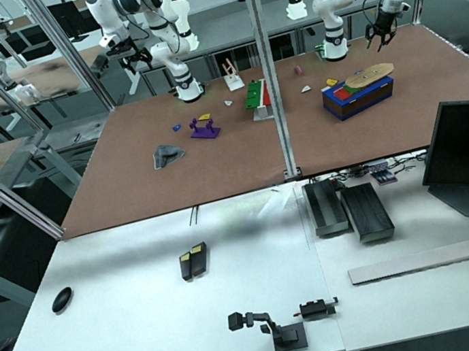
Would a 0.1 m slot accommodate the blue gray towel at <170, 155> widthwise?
No

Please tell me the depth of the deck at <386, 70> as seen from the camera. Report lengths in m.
1.56 m

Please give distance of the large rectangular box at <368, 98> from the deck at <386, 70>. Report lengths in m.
0.19 m

